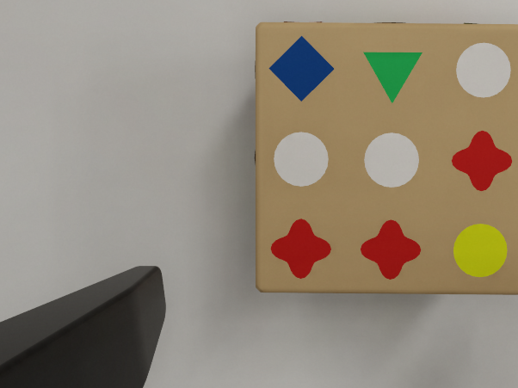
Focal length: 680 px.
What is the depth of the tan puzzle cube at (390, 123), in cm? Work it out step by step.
Real span ≈ 5.5 cm
Endpoints: (389, 293), (392, 22)
Span in the image = √((392 - 389)² + (293 - 22)²) = 271 px
Depth = focal length · real span / span in the image = 680 · 5.5 / 271 = 13.8 cm
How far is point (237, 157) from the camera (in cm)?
19.4
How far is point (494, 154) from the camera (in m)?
0.14
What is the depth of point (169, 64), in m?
0.19
